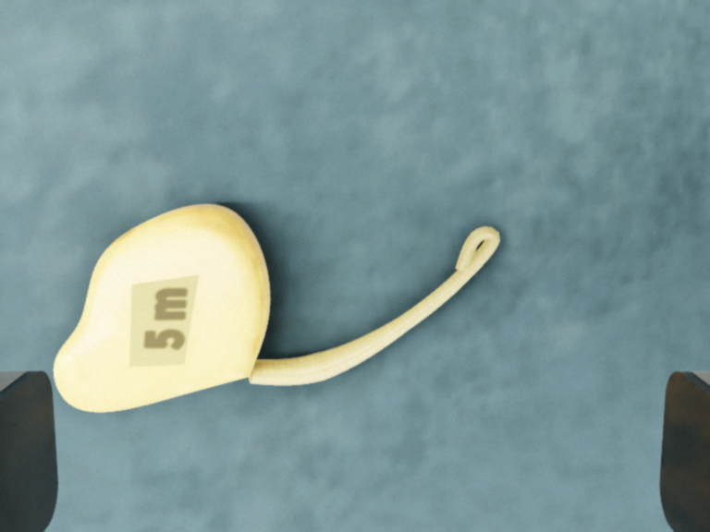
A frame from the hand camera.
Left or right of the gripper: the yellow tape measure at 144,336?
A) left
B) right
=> A
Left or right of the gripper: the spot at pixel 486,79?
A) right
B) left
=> A
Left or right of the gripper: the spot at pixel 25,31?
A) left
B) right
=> A
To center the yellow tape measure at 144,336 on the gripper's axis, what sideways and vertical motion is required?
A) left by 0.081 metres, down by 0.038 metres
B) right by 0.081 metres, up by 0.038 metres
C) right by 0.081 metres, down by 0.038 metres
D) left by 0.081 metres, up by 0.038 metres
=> A
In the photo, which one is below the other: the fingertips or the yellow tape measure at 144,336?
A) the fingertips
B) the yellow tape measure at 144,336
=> A
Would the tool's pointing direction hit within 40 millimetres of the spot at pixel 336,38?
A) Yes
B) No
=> B
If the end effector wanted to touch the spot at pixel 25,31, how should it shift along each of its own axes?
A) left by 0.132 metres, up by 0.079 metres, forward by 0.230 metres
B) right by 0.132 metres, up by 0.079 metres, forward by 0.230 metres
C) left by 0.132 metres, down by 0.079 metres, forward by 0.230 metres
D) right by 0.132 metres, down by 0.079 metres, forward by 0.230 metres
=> A
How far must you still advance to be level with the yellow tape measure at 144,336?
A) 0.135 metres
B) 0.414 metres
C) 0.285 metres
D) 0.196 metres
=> D
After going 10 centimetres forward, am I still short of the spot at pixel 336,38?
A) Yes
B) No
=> A
